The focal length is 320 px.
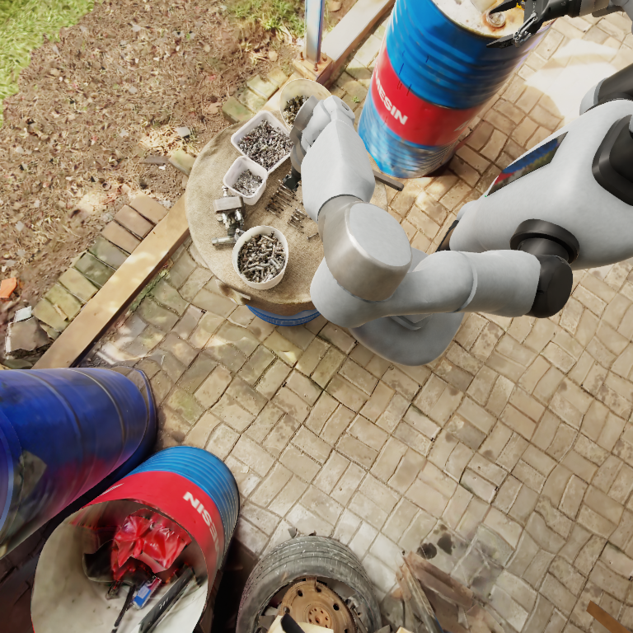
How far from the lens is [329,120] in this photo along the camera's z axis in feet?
1.784

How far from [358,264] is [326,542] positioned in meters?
1.692

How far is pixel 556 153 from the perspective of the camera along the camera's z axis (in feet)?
1.776

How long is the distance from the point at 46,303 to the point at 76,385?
75.6cm

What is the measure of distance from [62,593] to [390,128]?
238.6 centimetres

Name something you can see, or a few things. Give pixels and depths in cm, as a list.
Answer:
- steel valve block (232, 213): 88.3 cm
- small white box (242, 164): 90.9 cm
- large white rectangular box (260, 117): 93.4 cm
- white tub (321, 93): 91.3 cm

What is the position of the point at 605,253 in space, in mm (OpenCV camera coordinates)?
(458, -100, 515)

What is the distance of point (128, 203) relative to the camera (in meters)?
1.786

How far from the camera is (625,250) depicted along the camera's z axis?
503 mm

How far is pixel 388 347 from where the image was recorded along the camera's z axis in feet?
5.099

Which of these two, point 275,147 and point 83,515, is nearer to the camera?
point 275,147

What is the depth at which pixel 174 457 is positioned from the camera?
58.74 inches

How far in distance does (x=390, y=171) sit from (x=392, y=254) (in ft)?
5.928

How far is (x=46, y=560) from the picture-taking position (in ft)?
3.651

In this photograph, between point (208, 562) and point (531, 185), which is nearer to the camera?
point (531, 185)

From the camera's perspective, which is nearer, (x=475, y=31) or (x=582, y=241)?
(x=582, y=241)

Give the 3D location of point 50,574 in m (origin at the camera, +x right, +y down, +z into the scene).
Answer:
(-0.936, 0.910, 1.144)

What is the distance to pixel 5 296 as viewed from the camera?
1680 mm
